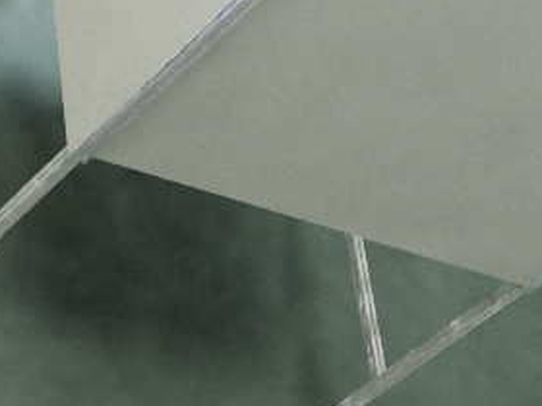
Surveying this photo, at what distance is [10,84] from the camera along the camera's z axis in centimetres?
515.2

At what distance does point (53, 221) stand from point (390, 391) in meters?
1.031

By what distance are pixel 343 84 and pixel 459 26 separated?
26.2cm

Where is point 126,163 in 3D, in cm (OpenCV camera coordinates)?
(-28.5, -7.9, 415.3)

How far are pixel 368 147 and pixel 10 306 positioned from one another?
3.371 feet

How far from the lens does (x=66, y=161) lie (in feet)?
13.578

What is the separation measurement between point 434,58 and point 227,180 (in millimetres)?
532

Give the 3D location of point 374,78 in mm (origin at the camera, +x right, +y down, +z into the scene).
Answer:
(199, -240, 4016)

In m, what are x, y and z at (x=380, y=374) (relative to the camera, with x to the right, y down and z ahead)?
(0.268, 0.420, 5.121)

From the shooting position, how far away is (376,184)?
4.335 metres

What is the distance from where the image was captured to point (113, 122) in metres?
4.025

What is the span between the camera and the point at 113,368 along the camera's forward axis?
4.873 m

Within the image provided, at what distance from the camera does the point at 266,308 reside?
530.0cm

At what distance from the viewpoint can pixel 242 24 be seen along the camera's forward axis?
3822mm

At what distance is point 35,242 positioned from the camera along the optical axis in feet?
16.171

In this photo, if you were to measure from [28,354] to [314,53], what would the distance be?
120.0cm

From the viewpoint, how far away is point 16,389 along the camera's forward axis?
4662 millimetres
